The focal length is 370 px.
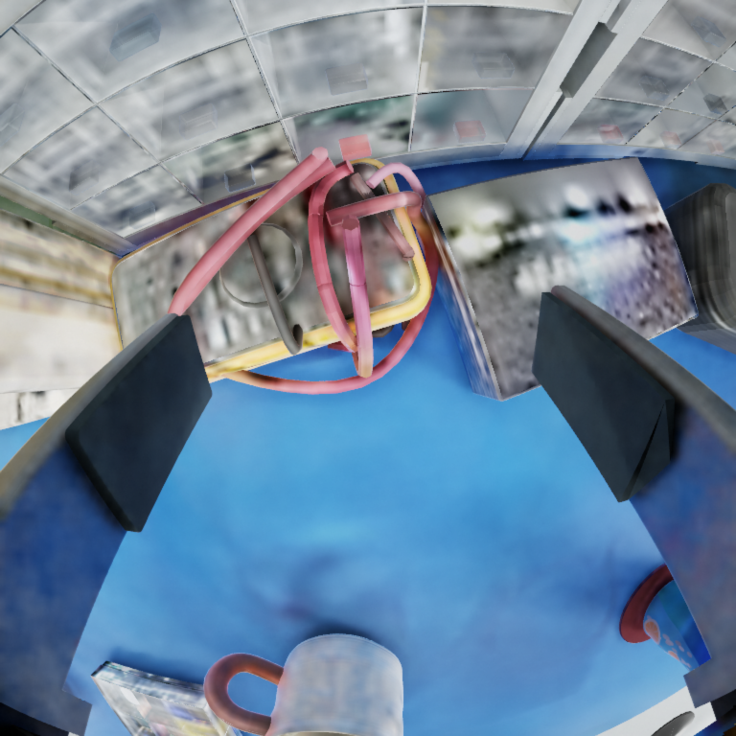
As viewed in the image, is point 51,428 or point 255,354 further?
point 255,354

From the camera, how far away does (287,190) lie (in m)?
0.14

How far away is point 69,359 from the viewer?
5.40 inches

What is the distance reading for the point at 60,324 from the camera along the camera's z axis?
5.24 inches

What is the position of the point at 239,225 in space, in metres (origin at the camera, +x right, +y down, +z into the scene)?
(-0.055, -0.061, 0.145)

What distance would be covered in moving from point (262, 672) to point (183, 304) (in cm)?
22.7

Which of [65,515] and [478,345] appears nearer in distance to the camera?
[65,515]

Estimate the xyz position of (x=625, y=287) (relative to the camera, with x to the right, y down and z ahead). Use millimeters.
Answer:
(131, -41, 154)

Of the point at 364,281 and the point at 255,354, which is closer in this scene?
the point at 364,281

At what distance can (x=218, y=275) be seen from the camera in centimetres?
16.9

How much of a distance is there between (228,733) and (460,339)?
379 millimetres

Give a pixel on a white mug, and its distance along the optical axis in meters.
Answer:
[352,694], 0.149 meters

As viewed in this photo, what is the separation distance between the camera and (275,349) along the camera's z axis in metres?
0.17

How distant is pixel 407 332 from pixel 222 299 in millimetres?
94

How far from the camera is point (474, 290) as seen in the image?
157 mm

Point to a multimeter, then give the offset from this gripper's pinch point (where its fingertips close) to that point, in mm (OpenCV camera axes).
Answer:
[393, 231], offset (12, -55, 78)

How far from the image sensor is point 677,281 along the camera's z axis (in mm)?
153

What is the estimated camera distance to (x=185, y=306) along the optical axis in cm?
15.8

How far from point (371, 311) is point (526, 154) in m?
0.15
